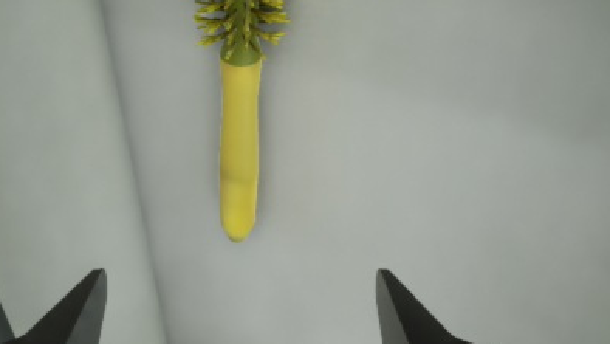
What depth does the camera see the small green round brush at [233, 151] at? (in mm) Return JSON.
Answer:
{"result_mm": 341}
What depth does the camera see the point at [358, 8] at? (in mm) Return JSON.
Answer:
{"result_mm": 299}
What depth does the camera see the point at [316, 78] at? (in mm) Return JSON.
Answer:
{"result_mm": 328}
